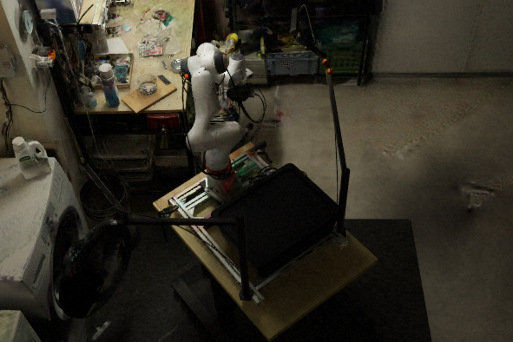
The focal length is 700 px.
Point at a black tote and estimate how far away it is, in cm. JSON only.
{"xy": [294, 224], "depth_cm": 302.7}
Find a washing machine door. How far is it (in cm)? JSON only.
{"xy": [108, 251], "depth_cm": 337.6}
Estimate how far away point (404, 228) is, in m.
4.04
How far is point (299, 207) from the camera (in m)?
3.08
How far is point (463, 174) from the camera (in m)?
4.26
